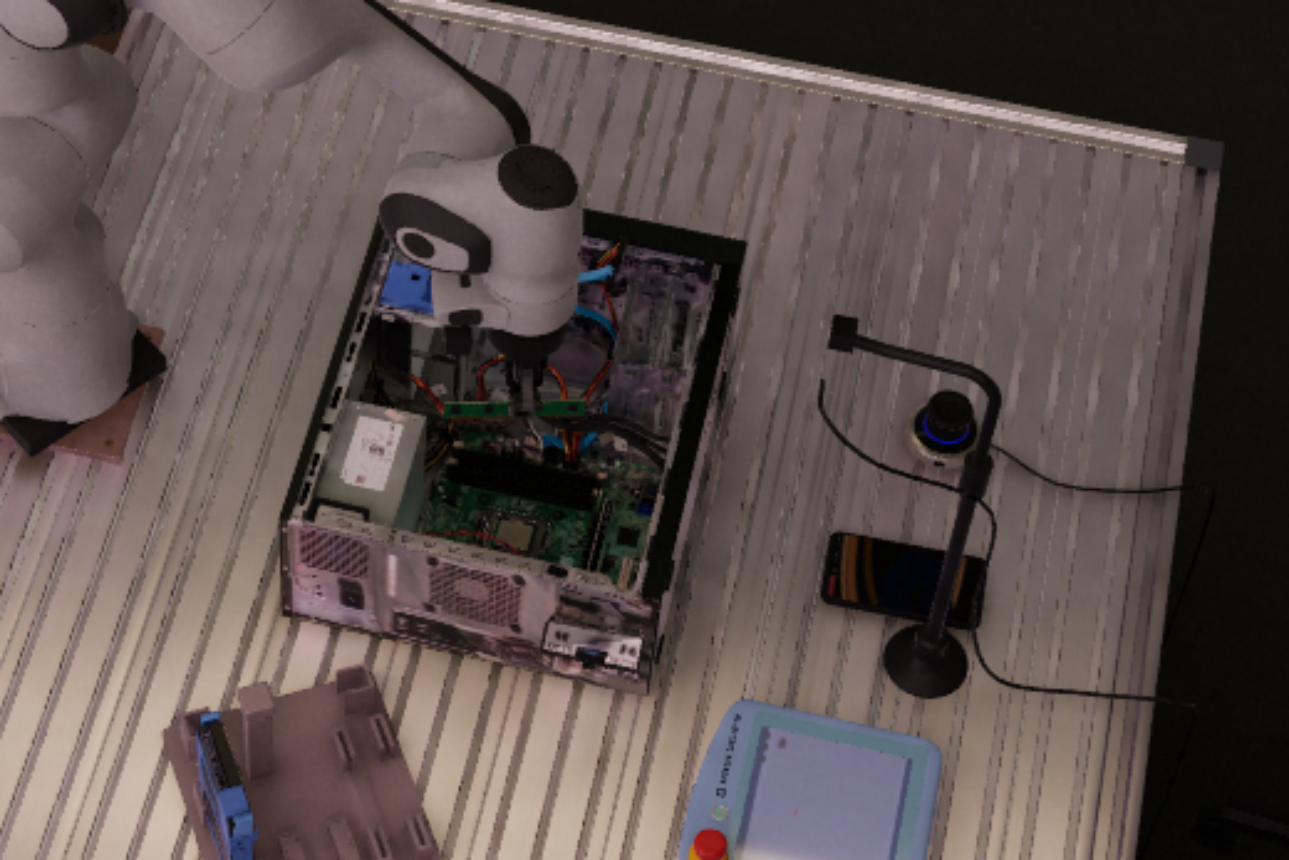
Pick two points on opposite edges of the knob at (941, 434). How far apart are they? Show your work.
Physical size ≈ 7.6 cm
Opposite edges: (918, 458), (971, 405)
Size in the image = √((971 − 918)² + (458 − 405)²) = 75 px
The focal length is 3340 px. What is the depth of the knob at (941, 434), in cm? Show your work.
Distance = focal length × physical size / size in the image = 3340 × 7.6 / 75 = 338.5 cm
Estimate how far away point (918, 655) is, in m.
3.21
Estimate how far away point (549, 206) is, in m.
2.87
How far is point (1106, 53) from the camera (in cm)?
473.8
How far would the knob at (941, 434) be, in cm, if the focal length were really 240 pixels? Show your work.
Distance = focal length × physical size / size in the image = 240 × 7.6 / 75 = 24.3 cm
